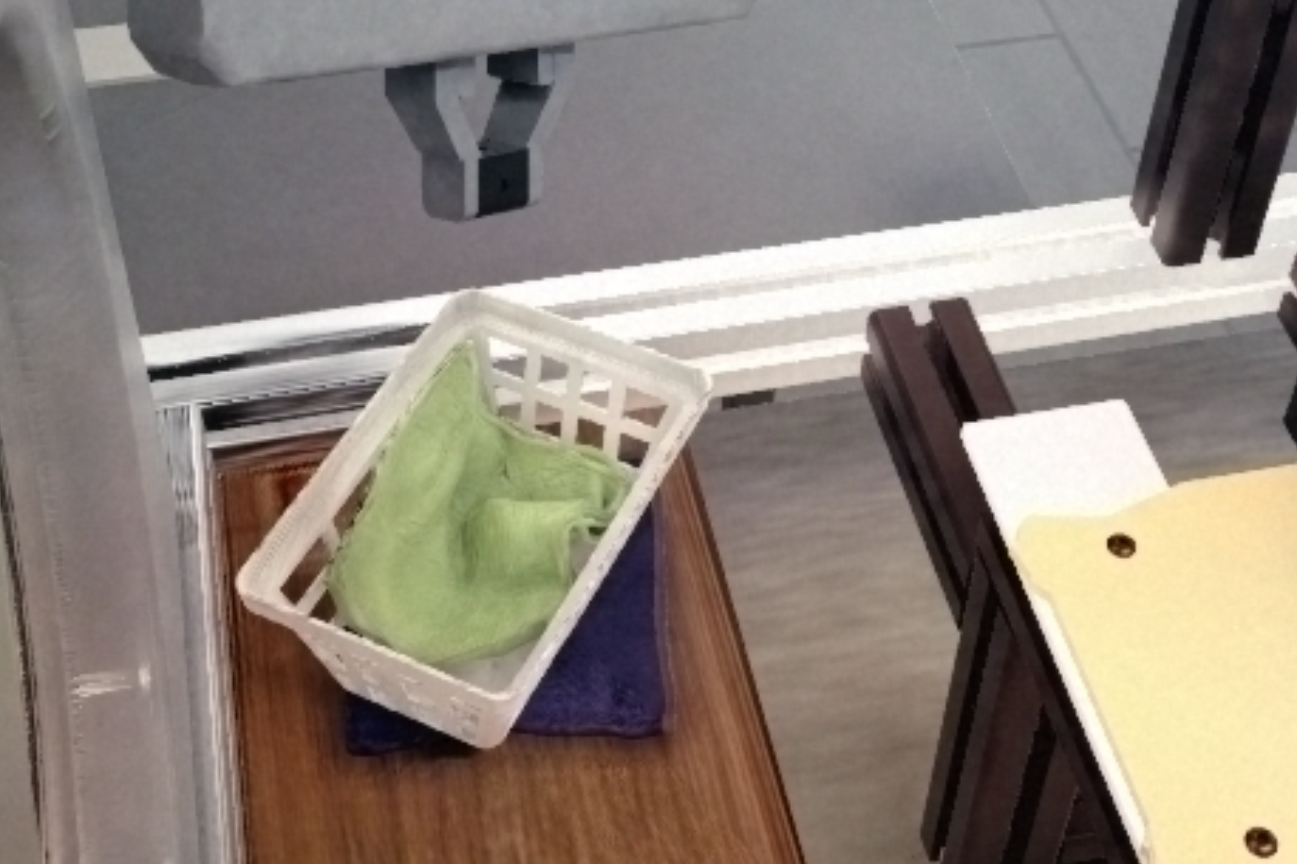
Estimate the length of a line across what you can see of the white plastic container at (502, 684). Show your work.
Real span ≈ 14.6 cm
Edges: (349, 691), (578, 323)
Span in pixels = √((578 − 349)² + (691 − 323)²) = 433 px
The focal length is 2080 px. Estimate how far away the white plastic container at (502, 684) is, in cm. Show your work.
Distance from the camera = focal length × real span / span in pixels = 2080 × 14.6 / 433 = 70.1 cm
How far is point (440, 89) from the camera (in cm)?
54.2
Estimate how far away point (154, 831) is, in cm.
56.1
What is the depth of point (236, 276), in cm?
102.1
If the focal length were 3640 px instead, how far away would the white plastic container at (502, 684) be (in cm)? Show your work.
Distance from the camera = focal length × real span / span in pixels = 3640 × 14.6 / 433 = 122.7 cm
